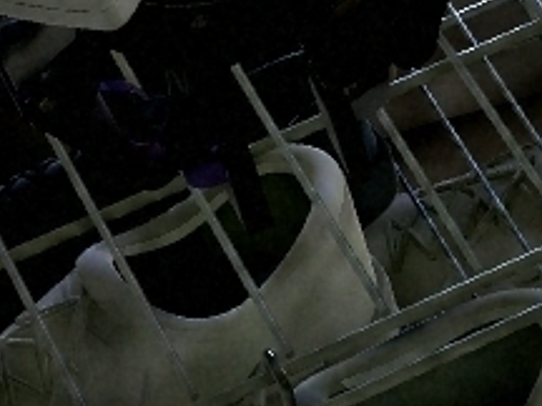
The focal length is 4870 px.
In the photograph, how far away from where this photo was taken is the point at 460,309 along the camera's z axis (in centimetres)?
189.4

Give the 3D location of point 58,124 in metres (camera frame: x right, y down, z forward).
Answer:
(-0.056, -0.021, 1.292)

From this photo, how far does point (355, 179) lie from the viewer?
1.360m

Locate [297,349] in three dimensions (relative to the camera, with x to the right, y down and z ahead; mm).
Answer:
(11, 59, 1959)

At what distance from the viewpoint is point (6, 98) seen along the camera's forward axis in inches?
81.15

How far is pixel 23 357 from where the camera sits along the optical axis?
1.935 metres

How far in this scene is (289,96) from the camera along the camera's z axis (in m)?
2.044

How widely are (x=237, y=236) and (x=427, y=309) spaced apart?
0.585m

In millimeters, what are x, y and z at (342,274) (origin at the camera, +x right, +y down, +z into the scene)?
(29, 29, 1953)

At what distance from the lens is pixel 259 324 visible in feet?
6.344

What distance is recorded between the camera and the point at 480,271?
1.427 metres

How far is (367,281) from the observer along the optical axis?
4.696 feet

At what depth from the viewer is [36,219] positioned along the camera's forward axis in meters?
1.994
